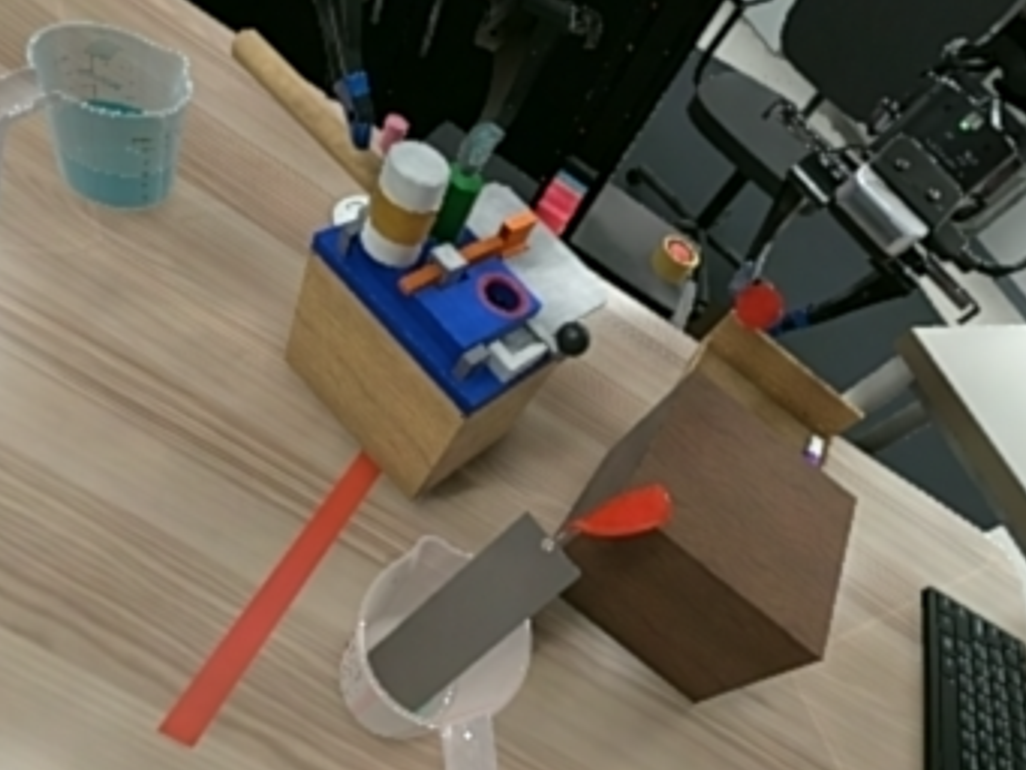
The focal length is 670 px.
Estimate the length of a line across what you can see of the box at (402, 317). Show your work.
True span: about 18.2 cm
Endpoints: (315, 231), (511, 426)
Span in pixels = sqrt((511 - 315)^2 + (426 - 231)^2) = 276 px
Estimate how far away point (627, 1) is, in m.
1.05
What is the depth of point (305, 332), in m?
0.45
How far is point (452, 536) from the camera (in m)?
0.47
